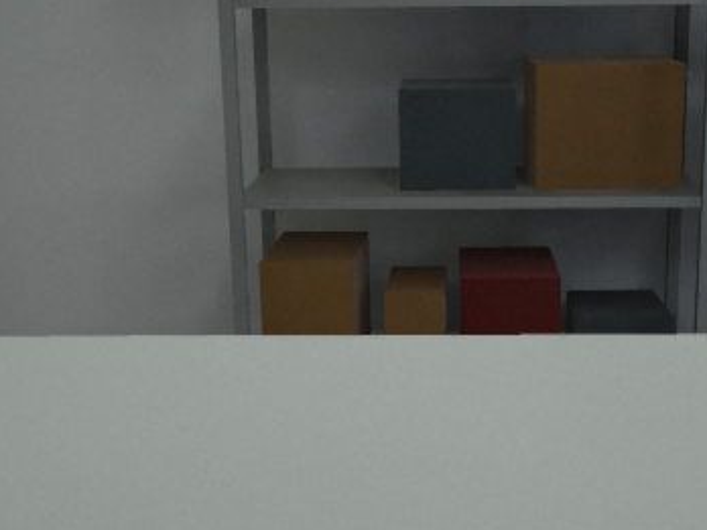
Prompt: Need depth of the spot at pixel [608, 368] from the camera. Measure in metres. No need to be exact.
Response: 0.26

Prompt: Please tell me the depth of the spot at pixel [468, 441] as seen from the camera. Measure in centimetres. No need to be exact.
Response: 22

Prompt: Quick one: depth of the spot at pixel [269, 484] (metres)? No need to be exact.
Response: 0.20

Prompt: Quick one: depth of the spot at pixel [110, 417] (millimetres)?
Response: 237

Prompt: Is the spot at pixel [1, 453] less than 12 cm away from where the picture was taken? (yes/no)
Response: no

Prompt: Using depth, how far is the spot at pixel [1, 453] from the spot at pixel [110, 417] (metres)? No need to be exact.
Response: 0.02

